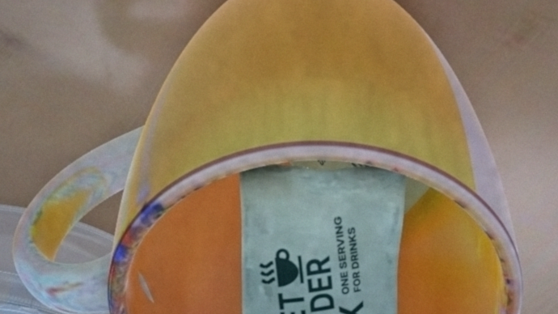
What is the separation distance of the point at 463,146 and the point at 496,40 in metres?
0.10

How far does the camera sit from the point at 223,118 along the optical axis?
18.8cm

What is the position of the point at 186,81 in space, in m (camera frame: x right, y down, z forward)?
(-0.020, -0.017, 0.212)

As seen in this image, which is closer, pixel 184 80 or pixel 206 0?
pixel 184 80

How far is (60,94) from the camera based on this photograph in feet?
0.96

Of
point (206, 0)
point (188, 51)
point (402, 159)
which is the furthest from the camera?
point (206, 0)

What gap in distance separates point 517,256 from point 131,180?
81 mm

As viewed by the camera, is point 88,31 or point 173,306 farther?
point 88,31

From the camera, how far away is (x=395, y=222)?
193mm

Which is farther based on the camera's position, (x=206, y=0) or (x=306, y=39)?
(x=206, y=0)

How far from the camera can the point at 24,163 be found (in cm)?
30.9

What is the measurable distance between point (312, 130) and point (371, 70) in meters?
0.03

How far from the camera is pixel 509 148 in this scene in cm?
30.3

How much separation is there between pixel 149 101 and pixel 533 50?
0.379 feet

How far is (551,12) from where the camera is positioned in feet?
0.90

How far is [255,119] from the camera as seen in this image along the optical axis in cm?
18.4

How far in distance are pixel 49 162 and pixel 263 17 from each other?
118 millimetres

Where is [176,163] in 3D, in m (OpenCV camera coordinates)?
(-0.020, 0.001, 0.186)

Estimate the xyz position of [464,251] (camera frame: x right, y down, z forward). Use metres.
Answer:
(0.046, 0.023, 0.235)

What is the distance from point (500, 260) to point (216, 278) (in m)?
0.09

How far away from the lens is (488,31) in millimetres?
278

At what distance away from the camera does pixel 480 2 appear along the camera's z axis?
27.2 centimetres

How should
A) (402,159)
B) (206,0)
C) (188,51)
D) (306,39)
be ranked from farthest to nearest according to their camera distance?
(206,0) → (188,51) → (306,39) → (402,159)
